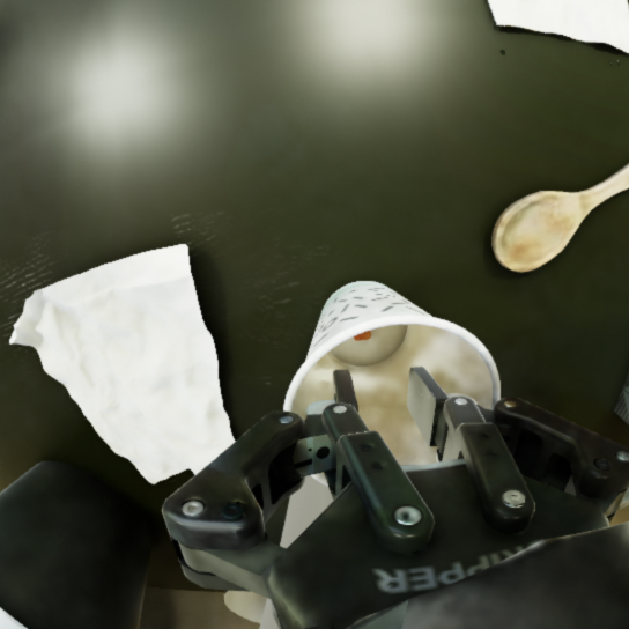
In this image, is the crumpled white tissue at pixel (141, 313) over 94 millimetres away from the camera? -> Yes.
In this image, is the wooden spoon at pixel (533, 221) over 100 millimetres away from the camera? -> Yes.
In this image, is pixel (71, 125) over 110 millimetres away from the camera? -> Yes.
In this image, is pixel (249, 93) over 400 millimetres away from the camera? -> No.
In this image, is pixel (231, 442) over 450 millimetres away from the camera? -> No.
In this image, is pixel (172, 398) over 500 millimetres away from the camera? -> No.
